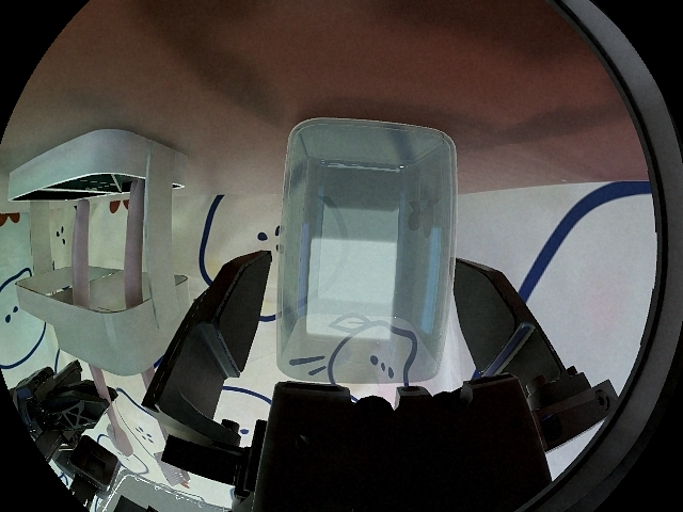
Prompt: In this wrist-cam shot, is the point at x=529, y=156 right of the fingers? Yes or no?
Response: yes

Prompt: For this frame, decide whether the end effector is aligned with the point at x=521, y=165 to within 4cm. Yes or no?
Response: no

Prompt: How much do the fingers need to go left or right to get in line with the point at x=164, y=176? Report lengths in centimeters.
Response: left: 10.2

